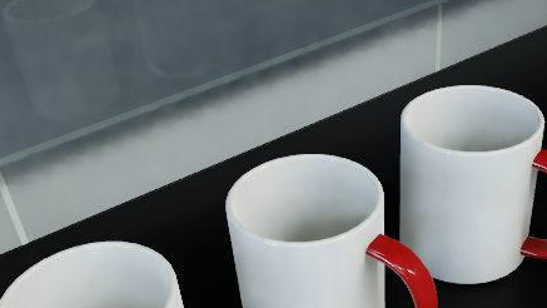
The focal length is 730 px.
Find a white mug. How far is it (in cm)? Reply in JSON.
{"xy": [458, 165], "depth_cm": 39.9}
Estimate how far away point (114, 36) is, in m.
0.484
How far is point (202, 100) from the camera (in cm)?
55.2
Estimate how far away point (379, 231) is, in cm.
36.8
